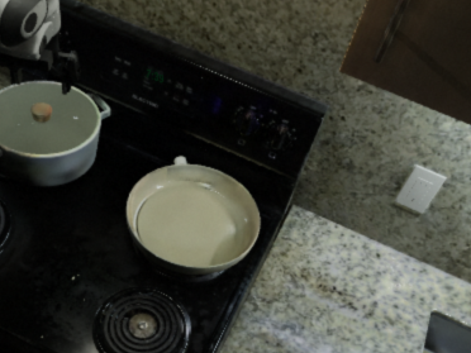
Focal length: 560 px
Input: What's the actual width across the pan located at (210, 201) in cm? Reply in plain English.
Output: The real-world width of the pan located at (210, 201) is close to 29.0 centimetres.
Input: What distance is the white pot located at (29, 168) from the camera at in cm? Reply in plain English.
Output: The camera sees the white pot located at (29, 168) at a depth of 116.8 centimetres.
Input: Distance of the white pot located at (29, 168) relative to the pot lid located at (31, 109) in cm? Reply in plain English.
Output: The estimated distance from the white pot located at (29, 168) to the pot lid located at (31, 109) is 13.0 centimetres.
